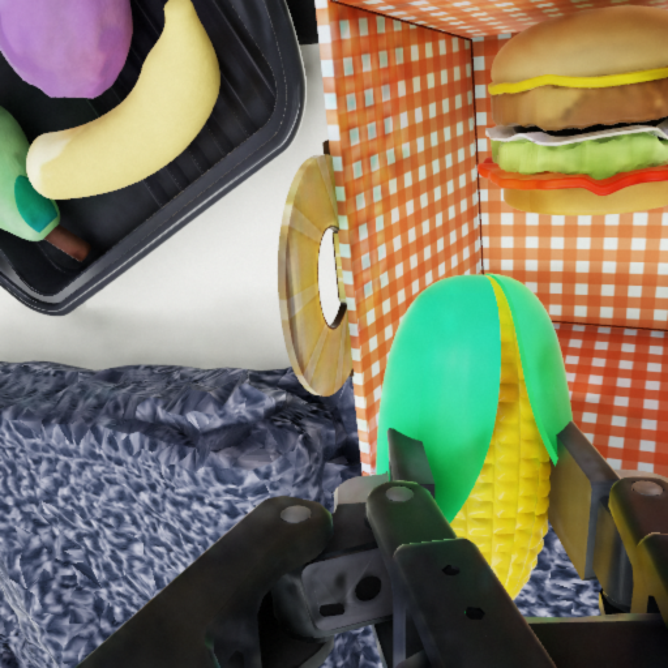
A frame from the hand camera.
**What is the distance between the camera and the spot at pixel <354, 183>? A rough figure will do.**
9 inches

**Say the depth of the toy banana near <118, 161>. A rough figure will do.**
13 inches

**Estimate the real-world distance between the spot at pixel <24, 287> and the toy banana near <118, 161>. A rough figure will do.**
5 inches

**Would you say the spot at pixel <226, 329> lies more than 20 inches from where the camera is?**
nope

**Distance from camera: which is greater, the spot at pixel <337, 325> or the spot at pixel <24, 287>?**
the spot at pixel <24, 287>

